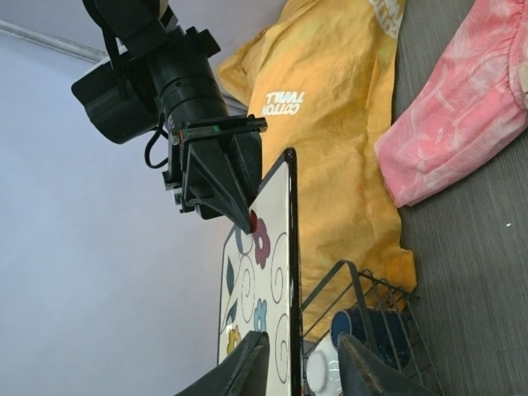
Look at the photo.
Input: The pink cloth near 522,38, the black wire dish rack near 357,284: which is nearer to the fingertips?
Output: The black wire dish rack
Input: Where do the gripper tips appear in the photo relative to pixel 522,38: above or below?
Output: Below
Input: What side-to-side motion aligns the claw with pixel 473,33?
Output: Right: 21.0 centimetres
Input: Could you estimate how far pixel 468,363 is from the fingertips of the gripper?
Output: ~31.9 centimetres
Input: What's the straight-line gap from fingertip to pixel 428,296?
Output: ~35.5 centimetres
